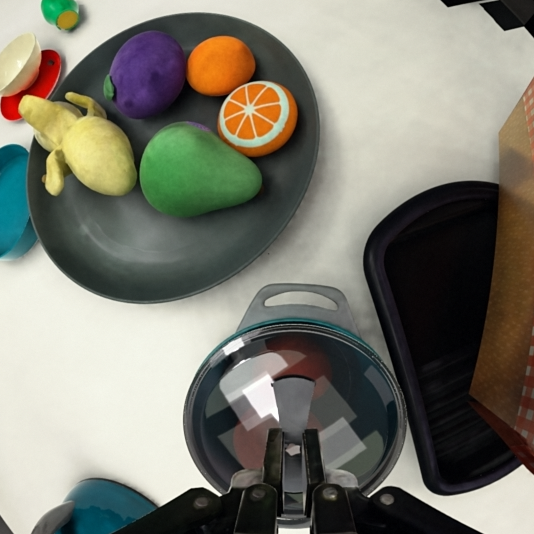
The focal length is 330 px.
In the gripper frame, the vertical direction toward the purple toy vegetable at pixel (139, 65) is up.
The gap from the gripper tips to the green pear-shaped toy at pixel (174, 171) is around 16.1cm.
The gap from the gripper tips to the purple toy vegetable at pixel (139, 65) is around 25.4cm.
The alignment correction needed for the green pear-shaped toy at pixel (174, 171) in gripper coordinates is 7.0cm left and 13.0cm up.
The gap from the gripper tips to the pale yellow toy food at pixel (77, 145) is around 22.8cm.
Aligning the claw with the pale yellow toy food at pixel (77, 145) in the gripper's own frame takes 15.1cm left and 15.5cm up.
